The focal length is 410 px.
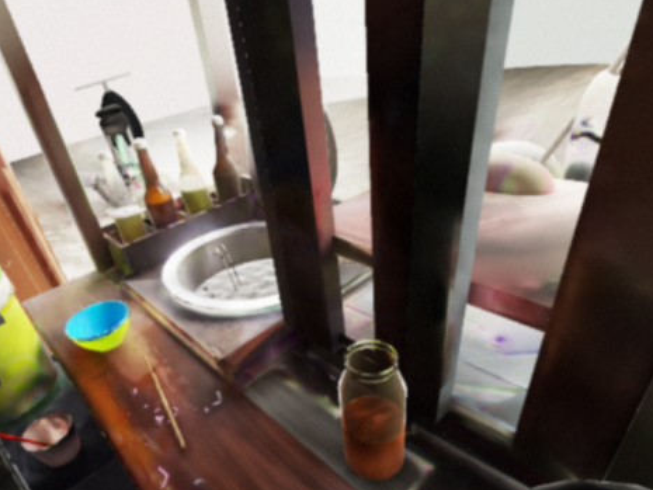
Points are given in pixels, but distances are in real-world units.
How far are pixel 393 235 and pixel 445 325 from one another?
0.109 metres

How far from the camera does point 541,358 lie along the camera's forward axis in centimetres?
38.8

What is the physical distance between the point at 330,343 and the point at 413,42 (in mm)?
402

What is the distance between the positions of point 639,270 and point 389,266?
0.223 m

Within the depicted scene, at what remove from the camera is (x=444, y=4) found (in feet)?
1.060

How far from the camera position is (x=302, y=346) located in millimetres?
682

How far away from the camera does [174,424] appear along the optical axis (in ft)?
1.789

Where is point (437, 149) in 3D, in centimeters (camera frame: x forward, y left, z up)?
(36.5, -8.8, 7.3)

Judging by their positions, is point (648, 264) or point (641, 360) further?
point (641, 360)

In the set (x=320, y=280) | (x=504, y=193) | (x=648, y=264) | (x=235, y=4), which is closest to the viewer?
(x=648, y=264)

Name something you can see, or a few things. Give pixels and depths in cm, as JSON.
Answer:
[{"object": "cup", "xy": [55, 428], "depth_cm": 70.0}, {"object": "bottle", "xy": [194, 193], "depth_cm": 106.6}]

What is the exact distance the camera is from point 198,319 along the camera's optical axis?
0.768 m

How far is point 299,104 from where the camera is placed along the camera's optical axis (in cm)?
47.2

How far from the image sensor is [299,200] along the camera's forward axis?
1.754ft

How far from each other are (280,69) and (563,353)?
1.292ft

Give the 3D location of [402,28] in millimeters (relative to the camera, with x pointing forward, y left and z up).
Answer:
(373, -57, 169)

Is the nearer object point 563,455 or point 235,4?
point 563,455

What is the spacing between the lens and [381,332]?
21.15 inches
